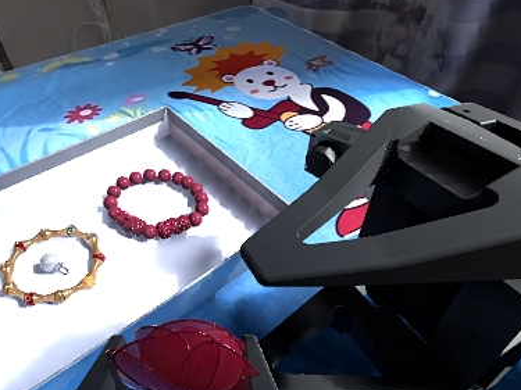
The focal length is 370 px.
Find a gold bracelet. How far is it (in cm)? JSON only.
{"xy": [29, 297], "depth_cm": 25.2}
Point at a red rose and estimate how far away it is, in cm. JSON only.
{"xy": [193, 365], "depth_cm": 9.5}
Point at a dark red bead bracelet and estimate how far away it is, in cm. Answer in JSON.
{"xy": [166, 225], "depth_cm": 28.9}
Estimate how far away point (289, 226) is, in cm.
10.4
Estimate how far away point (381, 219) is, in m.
0.154
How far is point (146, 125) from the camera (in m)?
0.358
